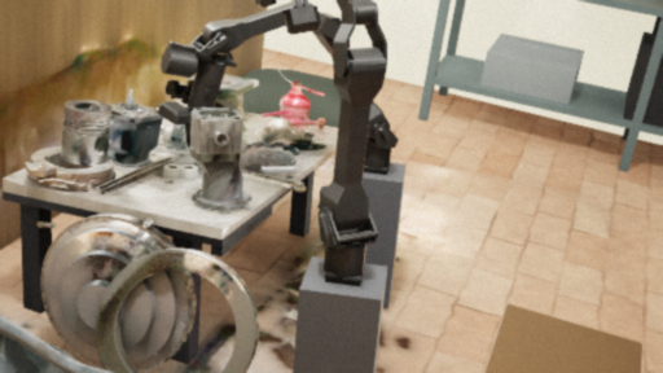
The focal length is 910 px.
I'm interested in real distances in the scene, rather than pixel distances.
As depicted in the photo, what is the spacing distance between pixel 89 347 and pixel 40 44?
30.57 inches

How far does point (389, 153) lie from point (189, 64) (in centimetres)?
53.6

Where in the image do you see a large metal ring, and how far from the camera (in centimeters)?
(108, 352), 170.4 centimeters

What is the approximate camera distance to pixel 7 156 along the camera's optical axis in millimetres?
2142

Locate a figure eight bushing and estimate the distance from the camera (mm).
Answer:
(176, 169), 1992 mm

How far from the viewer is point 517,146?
11.426ft

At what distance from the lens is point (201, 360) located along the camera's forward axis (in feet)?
6.33

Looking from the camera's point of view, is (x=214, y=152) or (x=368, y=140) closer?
(x=214, y=152)

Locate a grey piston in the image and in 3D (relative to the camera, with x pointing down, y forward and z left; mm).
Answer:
(91, 131), at (-114, 1884, 497)

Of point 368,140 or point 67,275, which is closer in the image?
point 67,275

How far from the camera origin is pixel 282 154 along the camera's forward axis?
2.14 m

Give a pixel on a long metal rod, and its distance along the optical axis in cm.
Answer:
[118,184], 190.1 cm

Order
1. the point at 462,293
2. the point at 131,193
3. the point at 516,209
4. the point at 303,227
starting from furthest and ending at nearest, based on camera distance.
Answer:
the point at 516,209 > the point at 303,227 > the point at 462,293 > the point at 131,193

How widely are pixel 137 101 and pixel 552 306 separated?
52.18 inches

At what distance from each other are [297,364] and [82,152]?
2.208 feet

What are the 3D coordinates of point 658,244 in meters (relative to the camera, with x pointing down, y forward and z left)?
(0.182, 2.878, -1.034)

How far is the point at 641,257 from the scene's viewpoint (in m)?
2.78

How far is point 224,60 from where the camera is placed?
75.02 inches

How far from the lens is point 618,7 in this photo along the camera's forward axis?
10.529ft

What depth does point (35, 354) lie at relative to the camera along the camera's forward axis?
1.77 metres

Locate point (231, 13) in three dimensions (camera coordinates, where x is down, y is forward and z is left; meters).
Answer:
(-0.611, 3.217, 0.355)

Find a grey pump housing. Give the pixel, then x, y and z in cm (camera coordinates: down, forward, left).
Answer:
[209, 135], at (-10.0, 177.4, 23.9)
